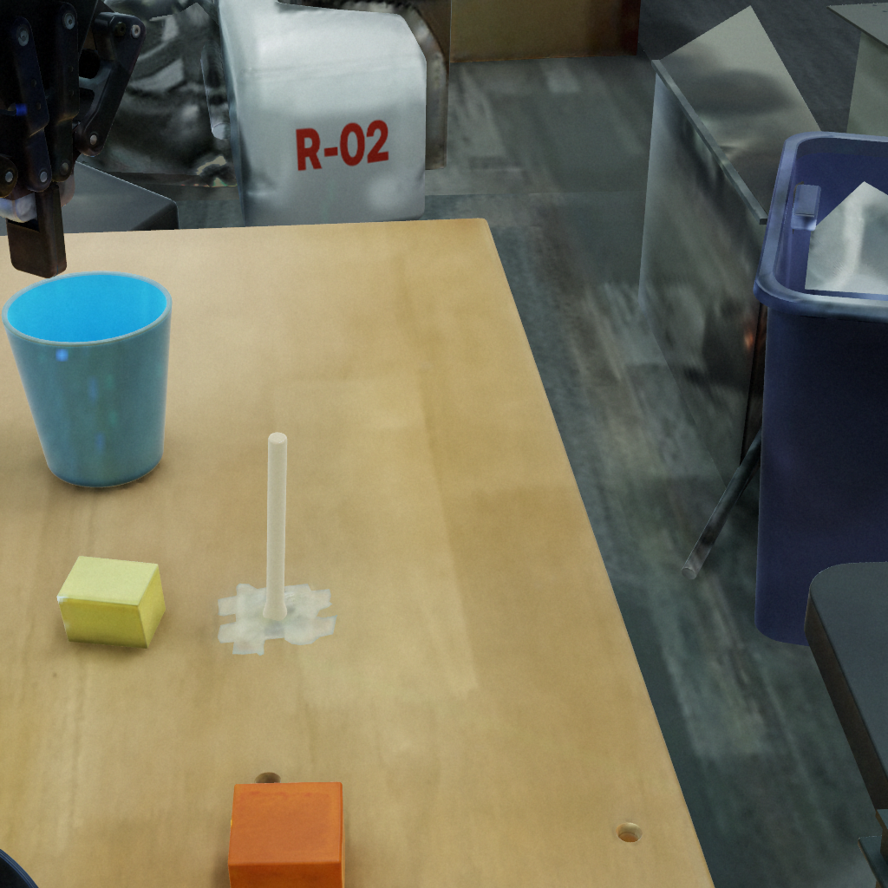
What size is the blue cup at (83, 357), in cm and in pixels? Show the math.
Actual span: about 10.4 cm
Edges: (76, 485), (88, 271)
Span in pixels = sqrt((88 - 76)^2 + (485 - 271)^2) = 214 px
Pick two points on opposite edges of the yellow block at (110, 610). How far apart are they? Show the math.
Actual span: about 3.5 cm
Edges: (107, 644), (115, 559)
Span in pixels = sqrt((115 - 107)^2 + (644 - 559)^2) = 85 px
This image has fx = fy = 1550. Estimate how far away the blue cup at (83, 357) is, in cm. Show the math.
Distance = focal length * actual span / span in pixels = 1550 * 10.4 / 214 = 75.3 cm
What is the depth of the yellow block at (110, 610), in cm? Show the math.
Distance = focal length * actual span / span in pixels = 1550 * 3.5 / 85 = 63.8 cm
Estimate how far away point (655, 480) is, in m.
2.128
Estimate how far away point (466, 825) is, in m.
0.550
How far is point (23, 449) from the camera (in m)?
0.767
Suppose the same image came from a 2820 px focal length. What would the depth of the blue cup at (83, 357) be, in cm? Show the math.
Distance = focal length * actual span / span in pixels = 2820 * 10.4 / 214 = 137.0 cm
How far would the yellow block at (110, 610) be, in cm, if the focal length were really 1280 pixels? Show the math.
Distance = focal length * actual span / span in pixels = 1280 * 3.5 / 85 = 52.7 cm
